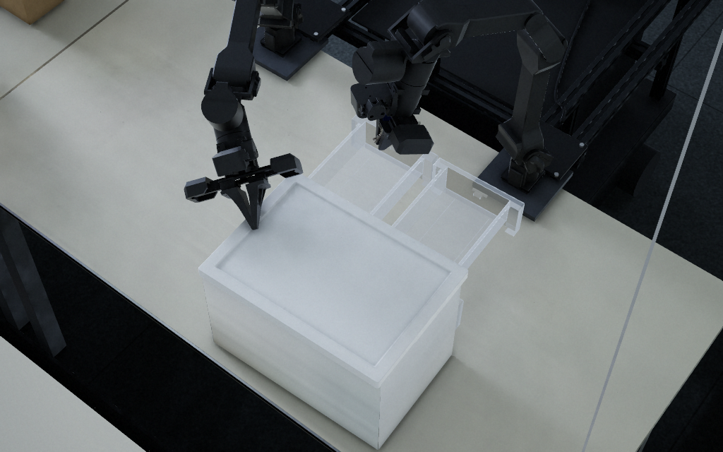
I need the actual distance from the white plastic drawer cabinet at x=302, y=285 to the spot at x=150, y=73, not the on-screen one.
Roughly 0.80 m.
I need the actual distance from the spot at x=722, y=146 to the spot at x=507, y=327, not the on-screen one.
Roughly 1.51 m.
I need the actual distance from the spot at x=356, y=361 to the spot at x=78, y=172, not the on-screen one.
Roughly 0.81 m.
